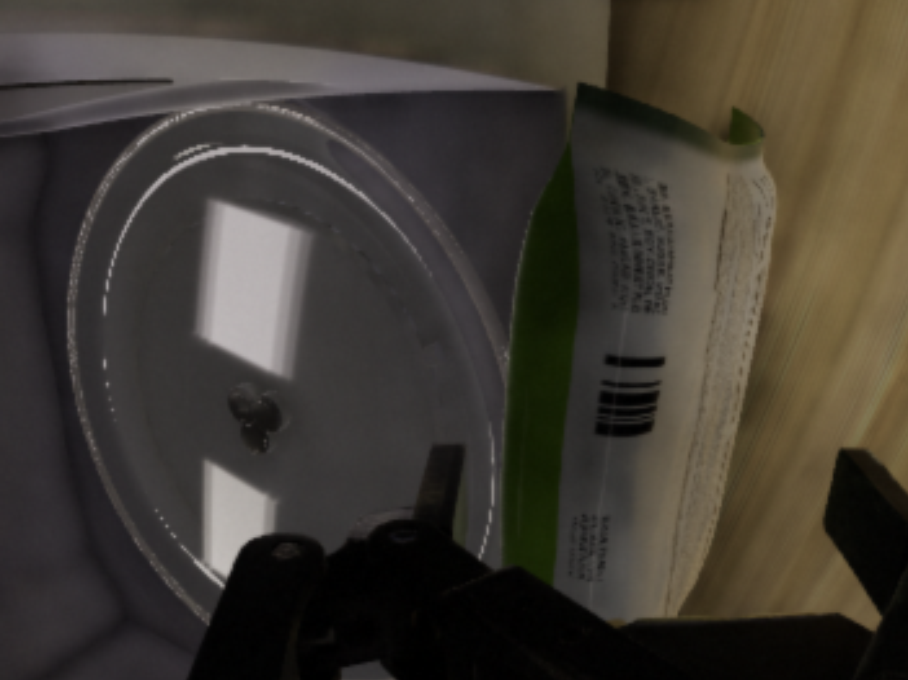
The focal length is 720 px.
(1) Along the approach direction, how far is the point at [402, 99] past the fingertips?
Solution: 2.5 in in the pointing direction.
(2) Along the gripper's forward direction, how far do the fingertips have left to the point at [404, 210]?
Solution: About 2.6 in along the axis.
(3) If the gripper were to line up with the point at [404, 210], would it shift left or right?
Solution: Easy: left.
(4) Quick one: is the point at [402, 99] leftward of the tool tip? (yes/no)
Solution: Yes
